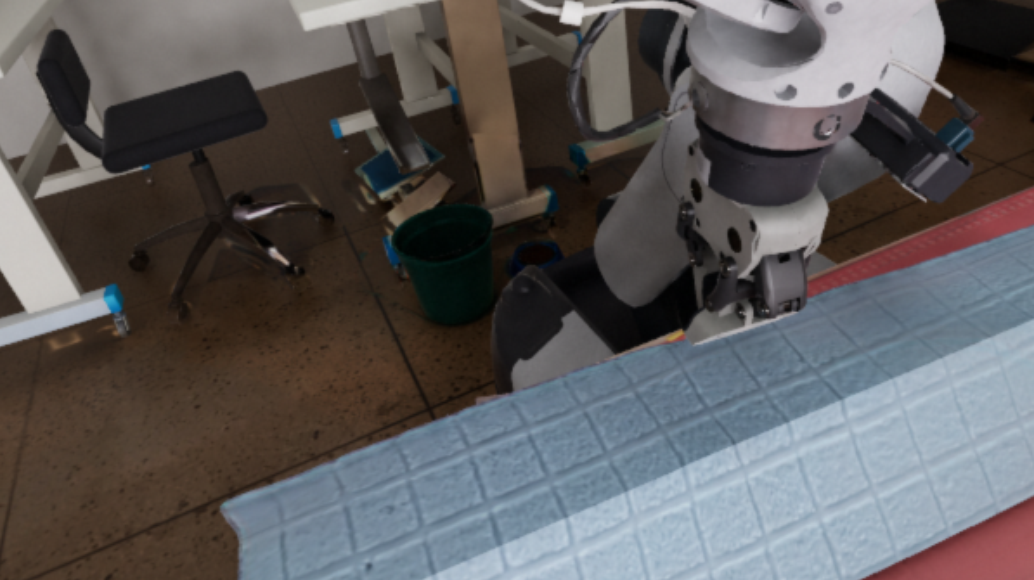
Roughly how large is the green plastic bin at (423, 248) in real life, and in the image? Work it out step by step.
Actual span: about 29.1 cm
Opposite edges: (442, 206), (442, 321)
Span in pixels = 321 - 206 = 115 px
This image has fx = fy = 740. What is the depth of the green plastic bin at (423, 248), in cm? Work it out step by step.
Distance = focal length * actual span / span in pixels = 740 * 29.1 / 115 = 187.3 cm
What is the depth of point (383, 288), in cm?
198.0
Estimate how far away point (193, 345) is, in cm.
188.1
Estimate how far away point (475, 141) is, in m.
1.874
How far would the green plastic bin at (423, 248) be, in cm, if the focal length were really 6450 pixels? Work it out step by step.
Distance = focal length * actual span / span in pixels = 6450 * 29.1 / 115 = 1632.1 cm
